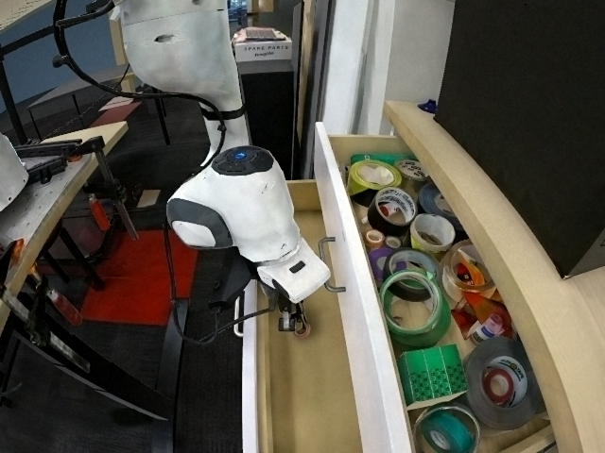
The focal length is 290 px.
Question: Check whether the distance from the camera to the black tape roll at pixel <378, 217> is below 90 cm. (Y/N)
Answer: Y

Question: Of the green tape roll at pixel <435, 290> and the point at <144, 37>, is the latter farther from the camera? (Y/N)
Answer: N

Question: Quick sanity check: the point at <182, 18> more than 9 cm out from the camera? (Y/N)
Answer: Y

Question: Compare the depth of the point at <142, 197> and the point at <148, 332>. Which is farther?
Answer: The point at <142, 197>

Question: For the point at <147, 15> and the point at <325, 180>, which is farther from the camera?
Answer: The point at <325, 180>

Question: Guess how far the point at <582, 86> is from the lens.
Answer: About 19.6 cm

